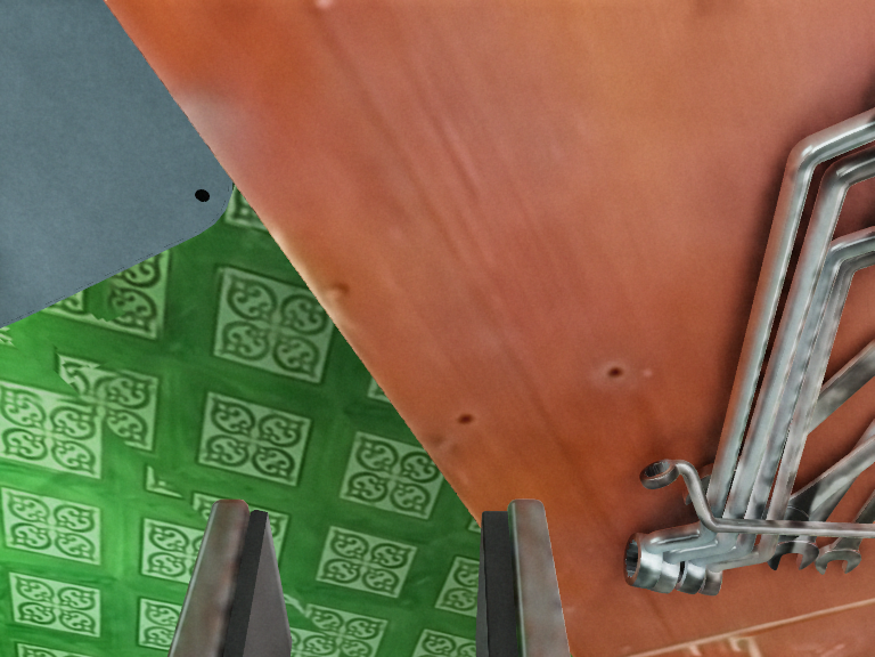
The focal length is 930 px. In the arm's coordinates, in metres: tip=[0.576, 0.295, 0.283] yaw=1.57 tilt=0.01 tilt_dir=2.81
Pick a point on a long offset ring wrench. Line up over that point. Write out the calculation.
Long offset ring wrench: pixel (750, 359)
Where the gripper would land: (411, 0)
Error right in the picture ≈ 0.120 m
Error up in the picture ≈ -0.125 m
Picture right, in the arm's axes = (cos(yaw), sin(yaw)) = (cos(1.57), sin(1.57)) = (0.001, 1.000)
Picture up, in the arm's axes = (-sin(yaw), cos(yaw)) = (-1.000, 0.001)
Move = error right × picture right + error up × picture up = 0.120 × (0.001, 1.000) + (-0.125) × (-1.000, 0.001) = (0.125, 0.120) m
New position = tip + move = (0.576, 0.295) + (0.125, 0.120) = (0.701, 0.415) m
Distance to move = √(0.125² + 0.120²) = 0.173 m
Lined up before the move (within 0.02 m)? 0.173 ≥ 0.02, so no
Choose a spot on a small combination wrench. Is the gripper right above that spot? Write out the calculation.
Small combination wrench: pixel (833, 550)
Where the gripper would land: (411, 0)
Error right in the picture ≈ 0.190 m
Error up in the picture ≈ -0.255 m
Picture right, in the arm's axes = (cos(yaw), sin(yaw)) = (cos(1.57), sin(1.57)) = (0.001, 1.000)
Picture up, in the arm's axes = (-sin(yaw), cos(yaw)) = (-1.000, 0.001)
Move = error right × picture right + error up × picture up = 0.190 × (0.001, 1.000) + (-0.255) × (-1.000, 0.001) = (0.255, 0.190) m
New position = tip + move = (0.576, 0.295) + (0.255, 0.190) = (0.831, 0.485) m
Distance to move = √(0.255² + 0.190²) = 0.318 m
Lined up (within 0.02 m)? 0.318 ≥ 0.02, so no
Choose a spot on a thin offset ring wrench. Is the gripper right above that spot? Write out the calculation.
Thin offset ring wrench: pixel (687, 470)
Where the gripper would land: (411, 0)
Error right in the picture ≈ 0.109 m
Error up in the picture ≈ -0.188 m
Picture right, in the arm's axes = (cos(yaw), sin(yaw)) = (cos(1.57), sin(1.57)) = (0.001, 1.000)
Picture up, in the arm's axes = (-sin(yaw), cos(yaw)) = (-1.000, 0.001)
Move = error right × picture right + error up × picture up = 0.109 × (0.001, 1.000) + (-0.188) × (-1.000, 0.001) = (0.188, 0.109) m
New position = tip + move = (0.576, 0.295) + (0.188, 0.109) = (0.764, 0.404) m
Distance to move = √(0.188² + 0.109²) = 0.217 m
Lined up (within 0.02 m)? 0.217 ≥ 0.02, so no
